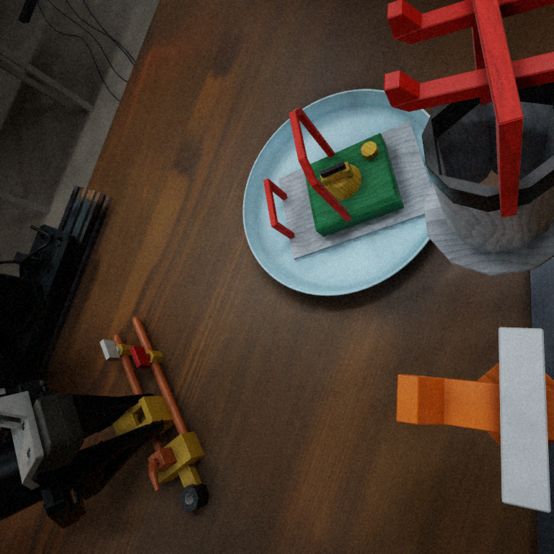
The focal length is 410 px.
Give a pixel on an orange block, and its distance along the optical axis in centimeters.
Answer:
(159,456), 35.6 centimeters

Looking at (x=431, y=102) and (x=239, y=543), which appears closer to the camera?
(x=431, y=102)

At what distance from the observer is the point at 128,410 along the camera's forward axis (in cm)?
38.3

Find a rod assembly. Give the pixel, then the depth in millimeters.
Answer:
[166, 408], 394 millimeters

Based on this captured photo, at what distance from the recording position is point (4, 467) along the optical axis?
1.023ft

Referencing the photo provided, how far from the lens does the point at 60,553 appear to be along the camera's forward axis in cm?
43.9

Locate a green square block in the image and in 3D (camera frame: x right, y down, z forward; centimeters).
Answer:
[360,187], at (6.8, -7.3, 33.1)

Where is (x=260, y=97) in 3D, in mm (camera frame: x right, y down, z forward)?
(-18, -194, 443)

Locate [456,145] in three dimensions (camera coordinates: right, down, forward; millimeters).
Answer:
(76, -56, 174)

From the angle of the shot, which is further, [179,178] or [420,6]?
[179,178]

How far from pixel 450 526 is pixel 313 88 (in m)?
0.391

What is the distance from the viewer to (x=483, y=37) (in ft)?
0.325

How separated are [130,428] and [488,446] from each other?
0.297m

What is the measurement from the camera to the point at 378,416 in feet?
1.026

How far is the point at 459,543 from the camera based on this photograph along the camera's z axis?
0.888ft

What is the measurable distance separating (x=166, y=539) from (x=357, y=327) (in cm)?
26.6

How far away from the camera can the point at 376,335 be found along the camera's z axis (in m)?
0.327

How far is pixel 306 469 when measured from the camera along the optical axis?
0.331m

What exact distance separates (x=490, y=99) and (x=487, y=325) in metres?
0.182

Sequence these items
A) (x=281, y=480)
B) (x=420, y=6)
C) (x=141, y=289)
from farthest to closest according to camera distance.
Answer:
(x=141, y=289), (x=420, y=6), (x=281, y=480)
